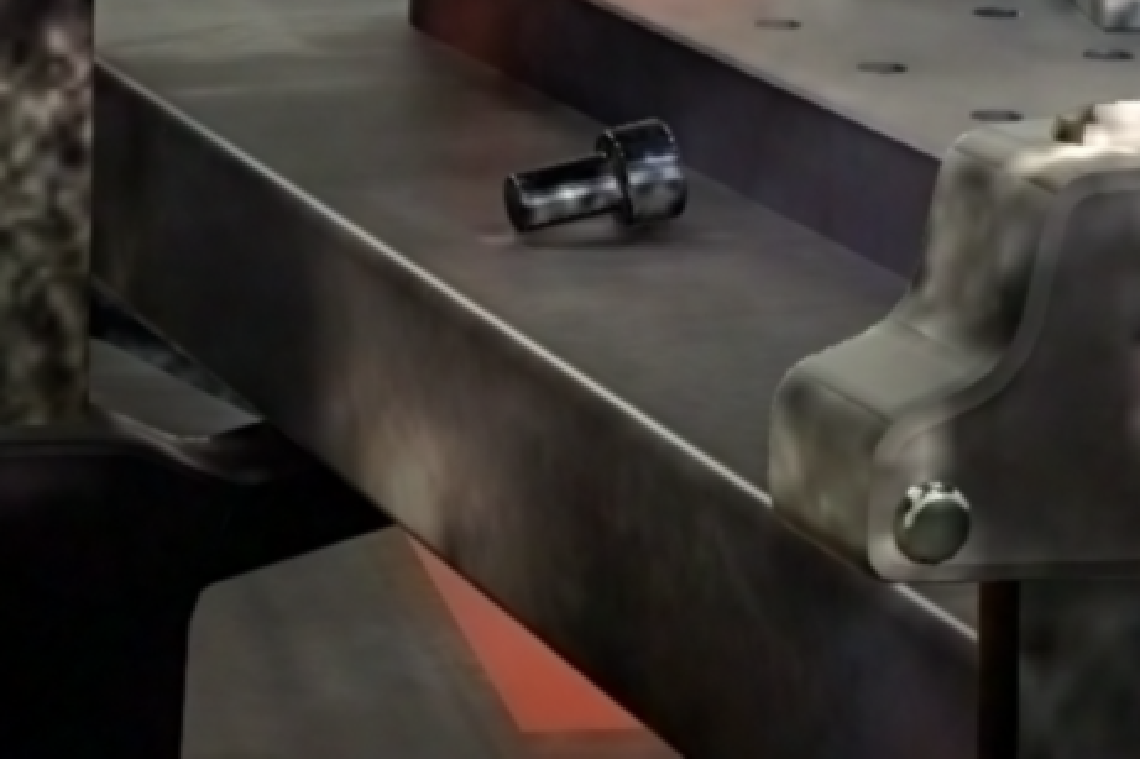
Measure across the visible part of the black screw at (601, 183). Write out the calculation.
Actual span: about 1.7 cm
Edge pixels: (507, 207), (682, 163)
Apparent span = sqrt((682 - 507)^2 + (207 - 163)^2) = 180 px
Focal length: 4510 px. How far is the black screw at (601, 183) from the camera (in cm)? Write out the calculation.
Distance from the camera = focal length * actual span / apparent span = 4510 * 1.7 / 180 = 42.6 cm
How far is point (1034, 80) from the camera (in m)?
0.442
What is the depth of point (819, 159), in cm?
43.0
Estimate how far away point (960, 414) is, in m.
0.247
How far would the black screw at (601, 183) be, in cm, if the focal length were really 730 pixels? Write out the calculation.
Distance from the camera = focal length * actual span / apparent span = 730 * 1.7 / 180 = 6.9 cm
